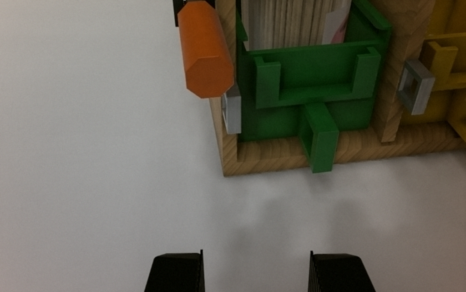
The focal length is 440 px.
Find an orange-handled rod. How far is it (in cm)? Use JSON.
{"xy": [206, 53], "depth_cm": 10.5}
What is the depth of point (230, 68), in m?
0.107
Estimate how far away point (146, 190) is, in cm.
18.6
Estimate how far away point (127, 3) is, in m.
0.336
